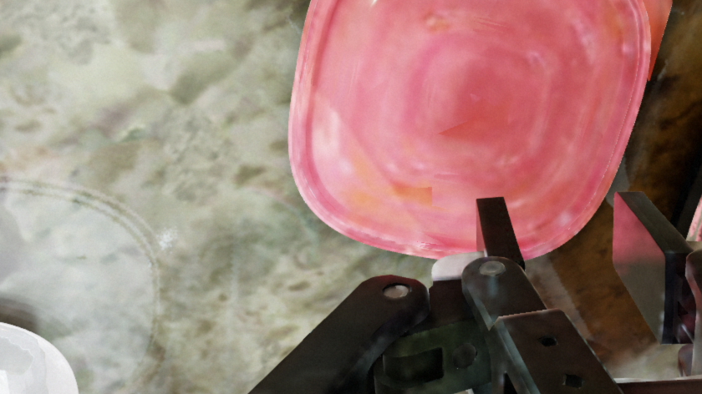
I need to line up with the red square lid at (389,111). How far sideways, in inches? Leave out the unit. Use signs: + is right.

-1.9

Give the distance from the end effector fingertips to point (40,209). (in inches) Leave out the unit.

9.5

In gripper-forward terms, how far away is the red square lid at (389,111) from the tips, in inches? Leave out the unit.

4.9

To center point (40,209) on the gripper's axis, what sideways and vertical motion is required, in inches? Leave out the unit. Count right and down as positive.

(-8.2, 1.7)

